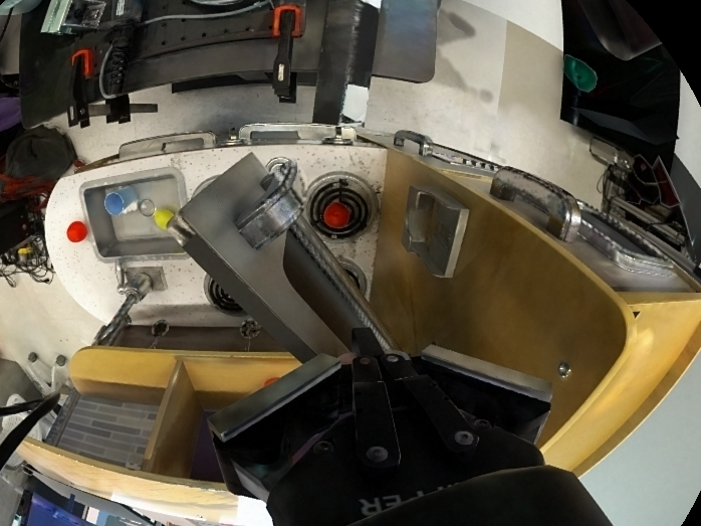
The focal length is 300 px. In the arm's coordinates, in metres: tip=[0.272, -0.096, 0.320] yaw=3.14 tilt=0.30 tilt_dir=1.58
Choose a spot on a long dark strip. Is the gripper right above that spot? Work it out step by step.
Long dark strip: at (349, 10)
Spot straight below the gripper: (322, 184)
Offset right in the image ≈ 0.029 m
Offset up in the image ≈ 0.250 m
Image right, in the arm's axes = (cos(yaw), sin(yaw)) = (cos(3.14), sin(3.14)) = (-1.000, 0.002)
Image up, in the arm's axes = (-sin(yaw), cos(yaw)) = (-0.002, -1.000)
Move = offset right × image right + offset up × image up = 0.029 × (-1.000, 0.002) + 0.250 × (-0.002, -1.000) = (-0.030, -0.250) m
Target = tip + move = (0.272, -0.096) + (-0.030, -0.250) = (0.242, -0.346) m
Length of the move = √((-0.030)² + (-0.250)²) = 0.252 m
Lined up (within 0.02 m)? 0.252 ≥ 0.02, so no
